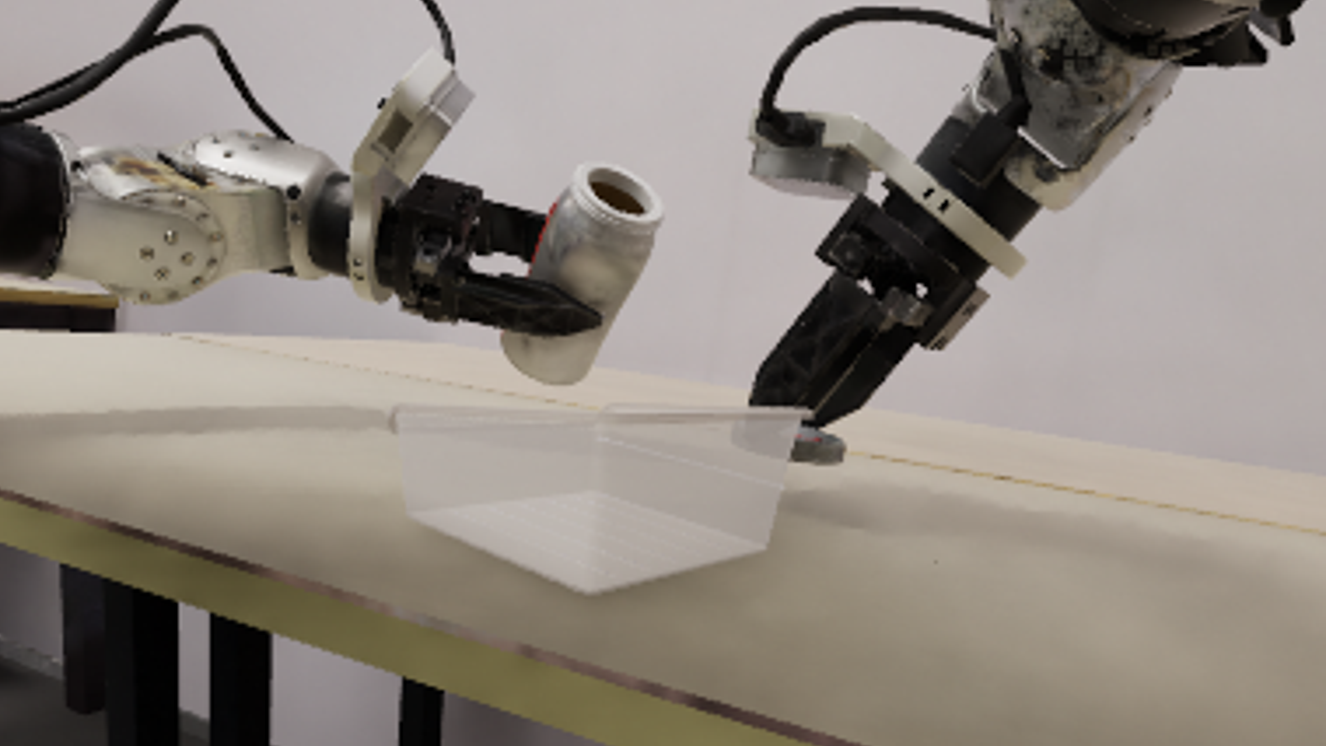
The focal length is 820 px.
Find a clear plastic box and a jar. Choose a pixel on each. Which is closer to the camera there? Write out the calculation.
Clear plastic box: pixel (656, 464), depth ≈ 22.1 cm
Jar: pixel (617, 246), depth ≈ 37.7 cm
Compare the depths: 22.1 < 37.7
Closer to the camera: clear plastic box
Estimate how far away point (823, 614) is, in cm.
22.7
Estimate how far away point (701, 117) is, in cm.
98.5
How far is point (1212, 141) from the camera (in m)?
0.796
